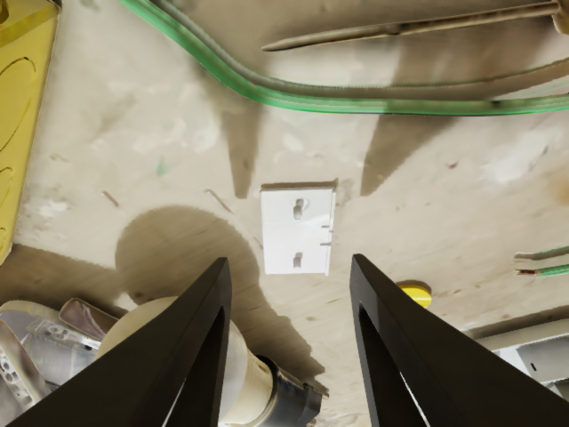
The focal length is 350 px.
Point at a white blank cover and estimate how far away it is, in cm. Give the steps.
Location: (297, 233)
Edges: (262, 230), (331, 230)
Span in the image = 331 - 262 = 69 px
Real span ≈ 2.5 cm
Distance = focal length × real span / span in the image = 350 × 2.5 / 69 = 12.7 cm
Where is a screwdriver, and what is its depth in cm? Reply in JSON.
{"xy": [541, 10], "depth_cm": 7.9}
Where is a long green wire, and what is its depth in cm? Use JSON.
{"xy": [180, 37], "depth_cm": 8.7}
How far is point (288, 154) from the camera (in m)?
0.111
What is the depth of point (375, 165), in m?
0.114
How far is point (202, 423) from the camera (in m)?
0.086
